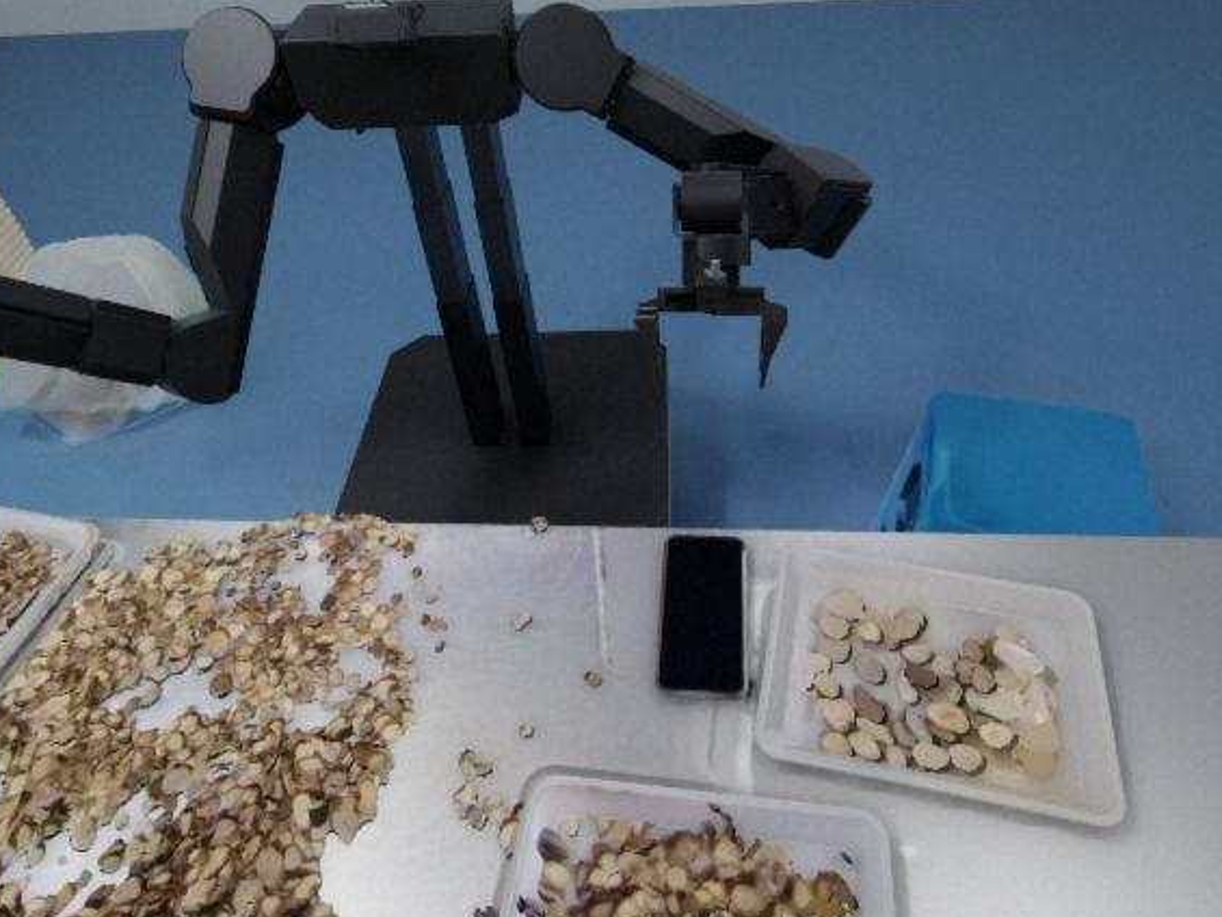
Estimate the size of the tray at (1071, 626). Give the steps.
Real span ≈ 27.3 cm
Edges: (765, 653), (1109, 713)
Apparent span = sqrt((1109 - 765)^2 + (713 - 653)^2) = 349 px
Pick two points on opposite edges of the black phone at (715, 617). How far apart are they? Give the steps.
Real span ≈ 7.8 cm
Edges: (660, 617), (746, 617)
Apparent span = 746 - 660 = 86 px
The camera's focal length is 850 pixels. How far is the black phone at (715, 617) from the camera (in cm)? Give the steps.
Depth = focal length * real span / apparent span = 850 * 7.8 / 86 = 77.1 cm
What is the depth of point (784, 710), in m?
0.708
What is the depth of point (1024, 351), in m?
2.127
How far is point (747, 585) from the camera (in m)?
0.802
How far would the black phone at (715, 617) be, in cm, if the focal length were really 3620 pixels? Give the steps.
Depth = focal length * real span / apparent span = 3620 * 7.8 / 86 = 328.3 cm
